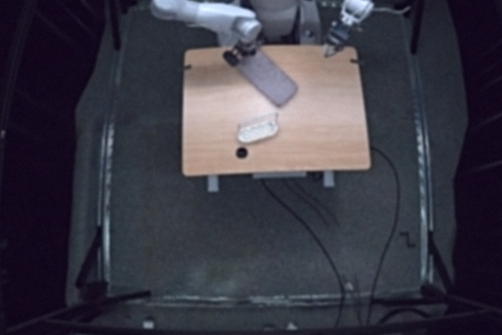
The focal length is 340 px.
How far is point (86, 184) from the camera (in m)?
2.01
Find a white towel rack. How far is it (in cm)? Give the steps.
Location: (266, 127)
Edges: (238, 134), (276, 123)
Size in pixels = sqrt((276 - 238)^2 + (134 - 123)^2) = 40 px
Physical size: about 16.0 cm
Distance = focal length * physical size / size in pixels = 340 * 16.0 / 40 = 136.0 cm
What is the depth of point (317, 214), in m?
2.03
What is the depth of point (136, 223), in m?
2.00
